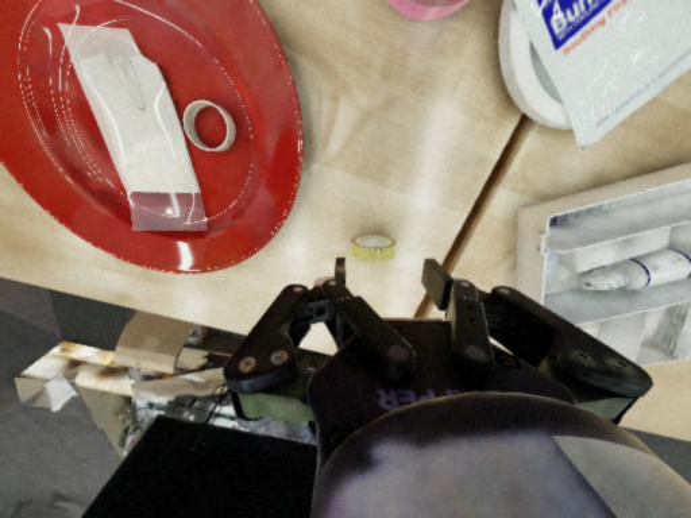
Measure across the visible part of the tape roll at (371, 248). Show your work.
Actual size ≈ 4.1 cm
Edge pixels: (350, 248), (395, 248)
Size in the image = 395 − 350 = 45 px
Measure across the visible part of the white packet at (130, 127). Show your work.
Actual size ≈ 6.6 cm
Edge pixels: (103, 137), (175, 111)
Size in the image = √((175 − 103)² + (137 − 111)²) = 77 px
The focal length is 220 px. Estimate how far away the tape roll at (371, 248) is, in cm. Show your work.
Depth = focal length × actual size / size in the image = 220 × 4.1 / 45 = 20.0 cm
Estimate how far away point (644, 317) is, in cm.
22.0
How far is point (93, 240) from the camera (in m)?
0.211
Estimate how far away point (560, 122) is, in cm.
17.4
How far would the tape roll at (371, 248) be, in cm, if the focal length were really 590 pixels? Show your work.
Depth = focal length × actual size / size in the image = 590 × 4.1 / 45 = 53.8 cm
